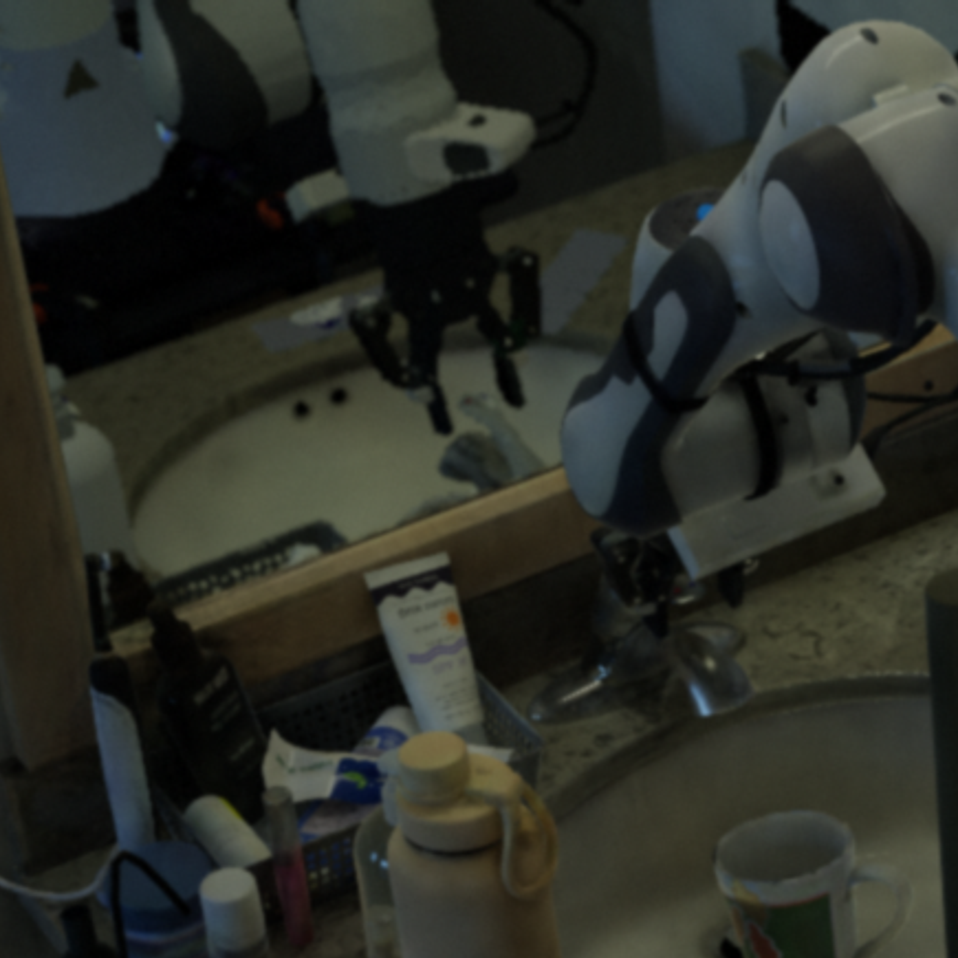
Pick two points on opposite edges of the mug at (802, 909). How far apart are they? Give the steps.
Actual size ≈ 11.8 cm
Edge pixels: (735, 932), (904, 875)
Size in pixels = √((904 - 735)² + (932 - 875)²) = 178 px
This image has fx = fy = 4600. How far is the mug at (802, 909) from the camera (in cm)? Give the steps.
Depth = focal length × actual size / size in pixels = 4600 × 11.8 / 178 = 304.9 cm
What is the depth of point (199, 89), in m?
2.79
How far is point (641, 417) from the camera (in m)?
2.60
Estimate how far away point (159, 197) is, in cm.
281.6
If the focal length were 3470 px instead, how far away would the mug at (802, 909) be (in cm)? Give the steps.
Depth = focal length × actual size / size in pixels = 3470 × 11.8 / 178 = 230.0 cm
